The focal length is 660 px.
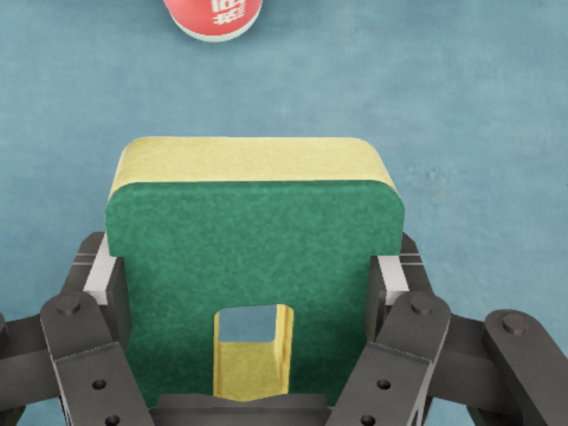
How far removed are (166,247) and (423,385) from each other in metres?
0.070

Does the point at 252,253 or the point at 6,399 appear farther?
the point at 252,253

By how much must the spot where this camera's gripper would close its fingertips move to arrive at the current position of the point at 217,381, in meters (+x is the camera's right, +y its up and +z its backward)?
(-0.010, -0.040, -0.006)

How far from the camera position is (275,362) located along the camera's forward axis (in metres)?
0.206

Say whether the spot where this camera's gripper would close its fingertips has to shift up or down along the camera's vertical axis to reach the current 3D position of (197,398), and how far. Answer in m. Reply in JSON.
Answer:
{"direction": "down", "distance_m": 0.025}

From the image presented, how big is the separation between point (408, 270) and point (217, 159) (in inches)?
2.15

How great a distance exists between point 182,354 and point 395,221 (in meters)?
0.067

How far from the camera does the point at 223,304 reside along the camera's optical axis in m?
0.168

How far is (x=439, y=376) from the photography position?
0.143 m

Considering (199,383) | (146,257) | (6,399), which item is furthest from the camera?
(199,383)

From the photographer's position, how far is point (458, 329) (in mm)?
145

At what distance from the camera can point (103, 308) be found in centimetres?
14.8

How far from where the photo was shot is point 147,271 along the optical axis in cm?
16.1

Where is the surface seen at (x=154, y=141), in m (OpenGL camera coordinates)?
(-0.034, 0.019, -0.173)

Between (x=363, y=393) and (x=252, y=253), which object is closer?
(x=363, y=393)

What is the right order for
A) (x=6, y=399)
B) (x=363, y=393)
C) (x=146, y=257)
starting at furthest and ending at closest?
(x=146, y=257) > (x=6, y=399) > (x=363, y=393)

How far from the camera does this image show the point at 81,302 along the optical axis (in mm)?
142

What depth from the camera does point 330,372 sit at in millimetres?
181

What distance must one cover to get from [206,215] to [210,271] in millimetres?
16

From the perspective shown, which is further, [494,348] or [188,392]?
[188,392]

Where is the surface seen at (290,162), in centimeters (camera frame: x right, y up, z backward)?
(0.2, 1.2, -16.3)

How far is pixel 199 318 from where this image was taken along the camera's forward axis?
0.170 metres

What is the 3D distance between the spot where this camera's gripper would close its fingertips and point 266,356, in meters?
0.044

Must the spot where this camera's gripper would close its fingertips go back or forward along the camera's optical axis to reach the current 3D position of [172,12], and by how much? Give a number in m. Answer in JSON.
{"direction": "forward", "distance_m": 0.153}

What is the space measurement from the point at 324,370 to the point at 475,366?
5.2 centimetres

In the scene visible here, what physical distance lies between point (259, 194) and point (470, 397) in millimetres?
64

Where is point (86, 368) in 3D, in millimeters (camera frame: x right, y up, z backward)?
(-36, -28, -118)
